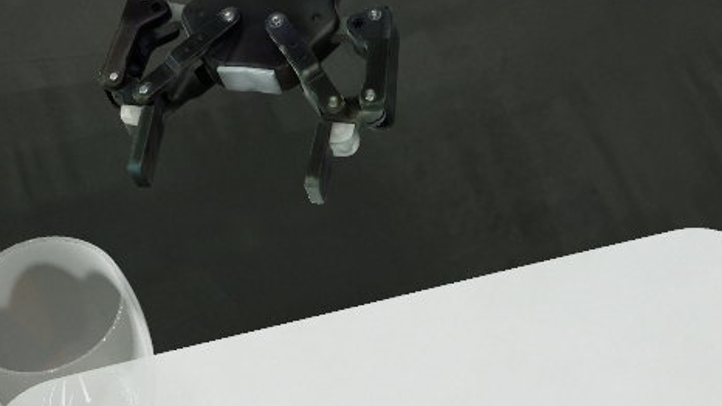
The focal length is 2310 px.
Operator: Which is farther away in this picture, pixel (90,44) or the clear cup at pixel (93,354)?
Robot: pixel (90,44)
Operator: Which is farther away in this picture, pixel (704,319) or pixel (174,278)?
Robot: pixel (174,278)
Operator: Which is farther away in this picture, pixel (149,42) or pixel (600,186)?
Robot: pixel (600,186)
